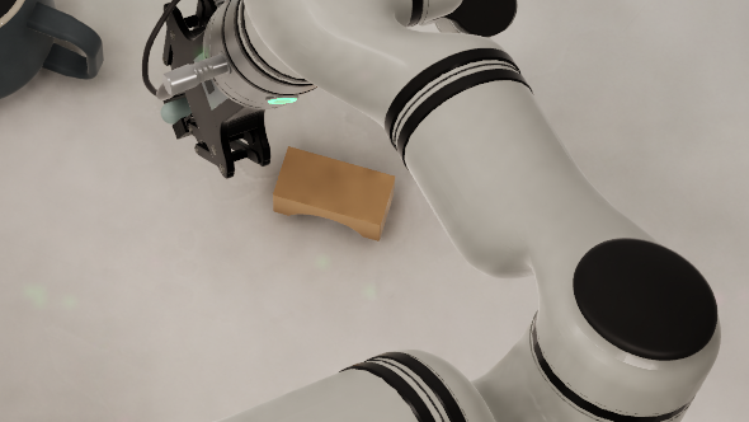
How wide is the light brown block at pixel [328, 198], for grasping purposes? Tell me briefly.
Maybe 0.03 m.
Work out how long the light brown block at pixel [328, 198] is. Tell me briefly.
0.06 m end to end.
So how far away from us is the light brown block at pixel [328, 198] in this picture? Tell me briefly.
Its depth is about 1.75 m.
